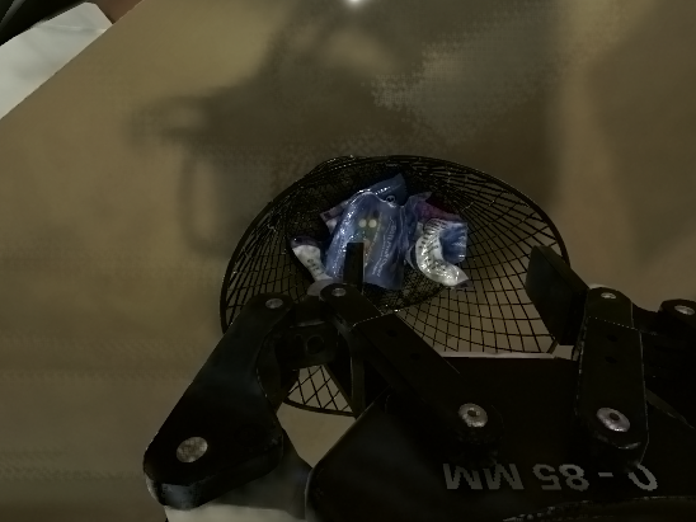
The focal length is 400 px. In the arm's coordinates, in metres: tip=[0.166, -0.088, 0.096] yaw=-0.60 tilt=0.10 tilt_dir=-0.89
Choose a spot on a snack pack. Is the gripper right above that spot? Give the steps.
Snack pack: at (436, 257)
Going straight down, the gripper lands at: (393, 170)
Gap right in the image ≈ 0.020 m
Gap up in the image ≈ -0.037 m
Image right, in the arm's axes = (cos(yaw), sin(yaw)) = (cos(-0.60), sin(-0.60)) = (0.825, -0.565)
Image up, in the arm's axes = (-sin(yaw), cos(yaw)) = (0.565, 0.825)
Move = gap right × image right + gap up × image up = 0.020 × (0.825, -0.565) + (-0.037) × (0.565, 0.825) = (-0.004, -0.042) m
New position = tip + move = (0.166, -0.088) + (-0.004, -0.042) = (0.162, -0.130) m
Length of the move = √((-0.004)² + (-0.042)²) = 0.042 m
Lined up (within 0.02 m)? 0.042 ≥ 0.02, so no
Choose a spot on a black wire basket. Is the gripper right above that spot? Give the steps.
Black wire basket: at (348, 164)
Going straight down, the gripper lands at: (393, 170)
Gap right in the image ≈ -0.038 m
Gap up in the image ≈ 0.033 m
Image right, in the arm's axes = (cos(yaw), sin(yaw)) = (cos(-0.60), sin(-0.60)) = (0.825, -0.565)
Image up, in the arm's axes = (-sin(yaw), cos(yaw)) = (0.565, 0.825)
Move = gap right × image right + gap up × image up = -0.038 × (0.825, -0.565) + 0.033 × (0.565, 0.825) = (-0.013, 0.049) m
New position = tip + move = (0.166, -0.088) + (-0.013, 0.049) = (0.153, -0.039) m
Length of the move = √((-0.013)² + 0.049²) = 0.051 m
Lined up (within 0.02 m)? 0.051 ≥ 0.02, so no
